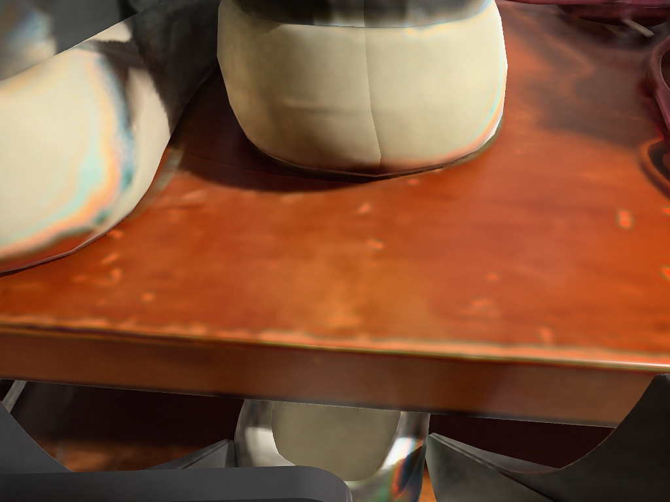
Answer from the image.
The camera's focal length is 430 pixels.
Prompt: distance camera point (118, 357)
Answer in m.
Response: 0.103

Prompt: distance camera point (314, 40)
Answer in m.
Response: 0.104

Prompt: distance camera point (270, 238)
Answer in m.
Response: 0.113

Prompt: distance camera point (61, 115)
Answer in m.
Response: 0.094

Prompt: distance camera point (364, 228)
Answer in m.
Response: 0.116

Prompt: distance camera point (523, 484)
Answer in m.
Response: 0.082

